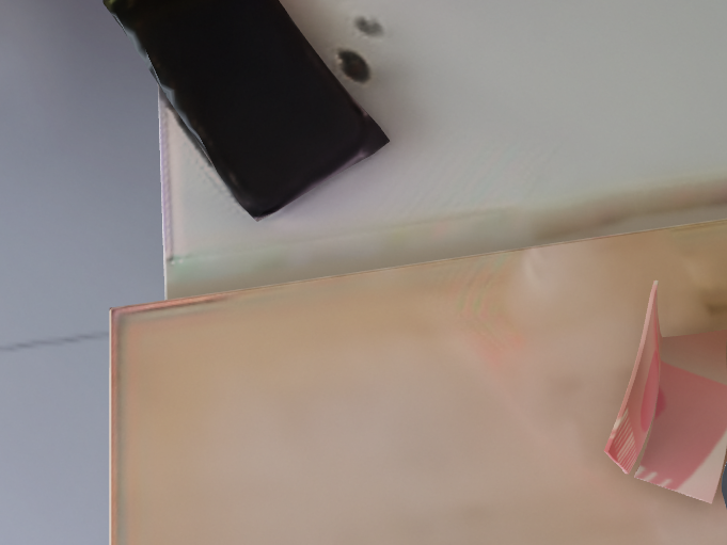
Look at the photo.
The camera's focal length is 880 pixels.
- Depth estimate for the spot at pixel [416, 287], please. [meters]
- ~0.392 meters
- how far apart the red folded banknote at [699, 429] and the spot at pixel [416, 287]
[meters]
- ~0.128 meters
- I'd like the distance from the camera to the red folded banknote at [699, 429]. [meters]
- ~0.354 meters
